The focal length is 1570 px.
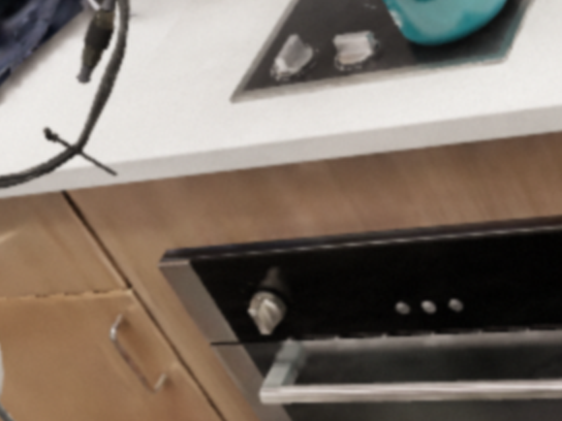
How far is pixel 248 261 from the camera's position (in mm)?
1589

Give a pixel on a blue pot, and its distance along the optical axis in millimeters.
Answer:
(426, 13), 1407 millimeters

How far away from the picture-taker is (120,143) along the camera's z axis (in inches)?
62.66

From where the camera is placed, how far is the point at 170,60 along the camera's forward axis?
5.522 feet

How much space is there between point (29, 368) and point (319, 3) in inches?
24.90

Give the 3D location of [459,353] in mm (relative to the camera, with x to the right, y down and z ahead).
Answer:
(178, 143, 1558)

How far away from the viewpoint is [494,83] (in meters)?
1.358

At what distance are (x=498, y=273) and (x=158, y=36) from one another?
511 mm

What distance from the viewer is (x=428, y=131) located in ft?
4.500

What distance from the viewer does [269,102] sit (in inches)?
59.66

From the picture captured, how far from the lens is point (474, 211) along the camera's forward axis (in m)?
1.451

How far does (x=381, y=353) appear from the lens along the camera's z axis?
1608 millimetres

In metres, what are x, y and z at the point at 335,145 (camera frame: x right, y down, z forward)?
(0.050, -0.059, 1.430)
